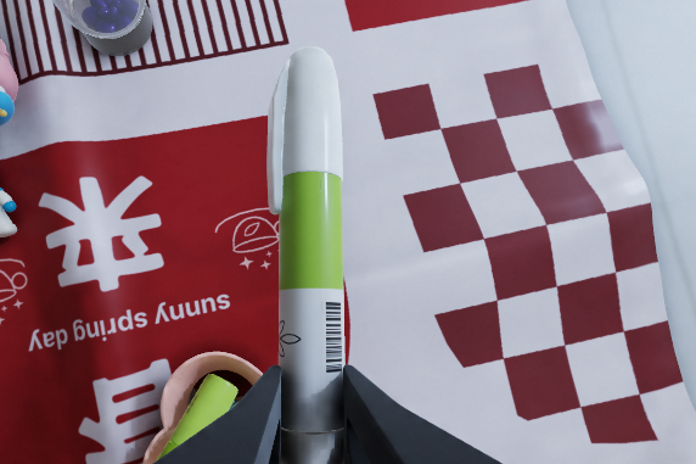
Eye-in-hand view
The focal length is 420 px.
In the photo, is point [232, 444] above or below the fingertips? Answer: below
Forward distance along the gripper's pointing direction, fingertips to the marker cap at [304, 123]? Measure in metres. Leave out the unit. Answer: 0.024
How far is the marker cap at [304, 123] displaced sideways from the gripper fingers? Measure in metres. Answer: left: 0.002
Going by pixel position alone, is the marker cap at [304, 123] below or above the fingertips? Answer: above
